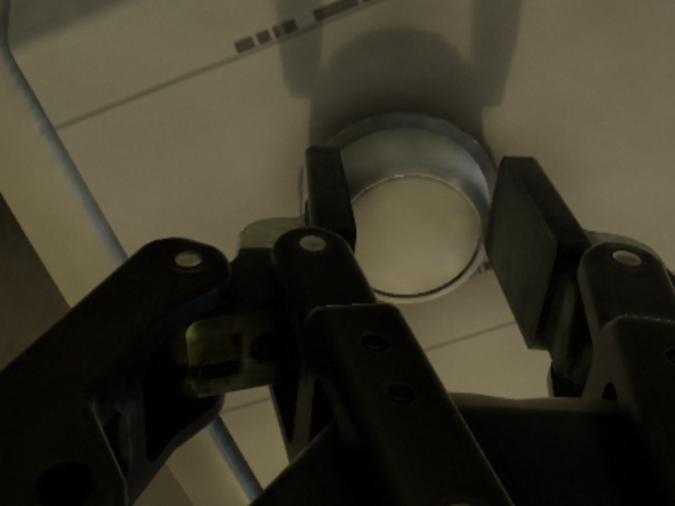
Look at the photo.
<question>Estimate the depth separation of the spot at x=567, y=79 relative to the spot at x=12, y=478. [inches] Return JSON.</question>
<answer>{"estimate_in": 4}</answer>
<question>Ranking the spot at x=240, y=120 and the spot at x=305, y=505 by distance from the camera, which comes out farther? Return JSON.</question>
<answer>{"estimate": "spot at x=240, y=120"}</answer>
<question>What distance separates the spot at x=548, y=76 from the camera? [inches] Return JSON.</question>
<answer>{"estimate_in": 7}</answer>
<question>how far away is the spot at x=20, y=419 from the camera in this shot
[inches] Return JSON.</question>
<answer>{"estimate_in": 3}</answer>
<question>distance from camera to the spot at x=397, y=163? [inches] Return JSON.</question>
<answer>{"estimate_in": 7}</answer>
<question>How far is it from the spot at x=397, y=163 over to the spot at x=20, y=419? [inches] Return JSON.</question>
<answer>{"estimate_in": 4}</answer>
